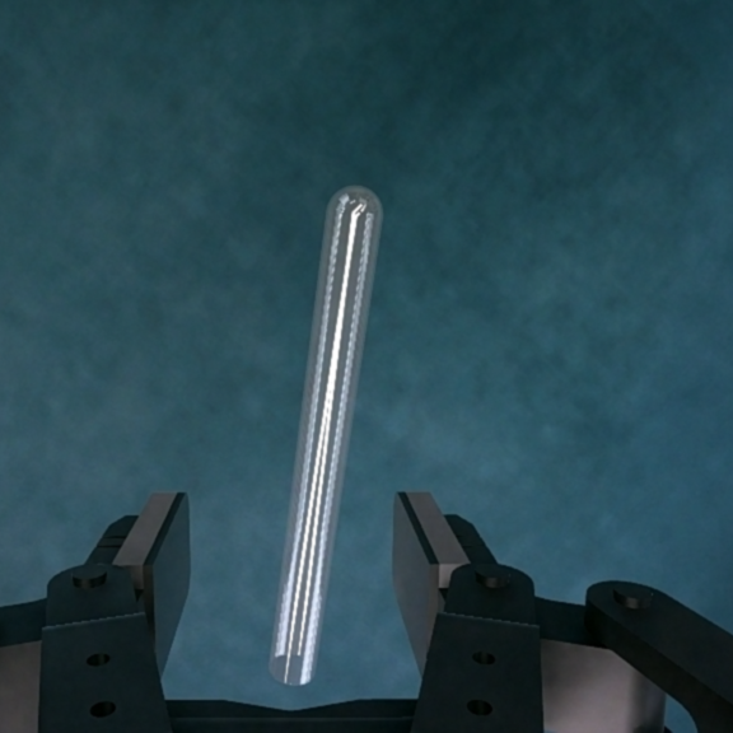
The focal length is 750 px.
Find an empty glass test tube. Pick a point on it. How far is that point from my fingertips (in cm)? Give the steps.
Where the fingertips would meet: at (291, 546), depth ≈ 15.2 cm
Empty glass test tube: at (328, 435), depth ≈ 27.6 cm
Forward = object depth - fingertip depth = 27.6 - 15.2 = 12.4 cm
Right of the fingertips ≈ 1.3 cm
Down from the fingertips ≈ -1.1 cm
Straight-line distance = √(forward² + right² + down²) = √(12.4² + 1.3² + (-1.1)²) = 12.5 cm
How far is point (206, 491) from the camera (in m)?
0.305
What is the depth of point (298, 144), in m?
0.266
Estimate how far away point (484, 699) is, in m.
0.075
